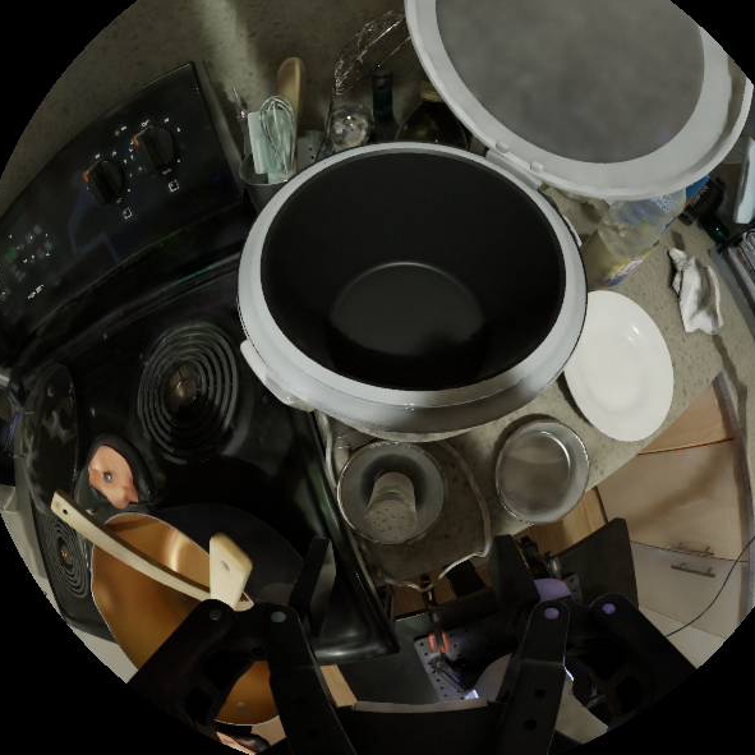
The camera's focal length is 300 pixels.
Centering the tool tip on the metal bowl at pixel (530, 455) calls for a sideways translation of 159 mm to the right.
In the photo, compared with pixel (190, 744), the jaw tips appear higher.
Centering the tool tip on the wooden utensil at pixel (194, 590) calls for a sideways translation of 200 mm to the left.
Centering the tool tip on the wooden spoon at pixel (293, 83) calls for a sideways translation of 123 mm to the left.
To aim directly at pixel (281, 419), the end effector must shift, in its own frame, down.
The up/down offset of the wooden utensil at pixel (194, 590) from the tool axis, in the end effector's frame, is 150 mm down.
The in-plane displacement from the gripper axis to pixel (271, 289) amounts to 96 mm to the left and 117 mm up.
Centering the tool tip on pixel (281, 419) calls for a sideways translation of 144 mm to the left.
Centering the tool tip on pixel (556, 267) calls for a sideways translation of 111 mm to the right.
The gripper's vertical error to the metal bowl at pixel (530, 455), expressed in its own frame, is 75 mm down.
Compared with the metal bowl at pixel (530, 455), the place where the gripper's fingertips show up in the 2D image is lower.
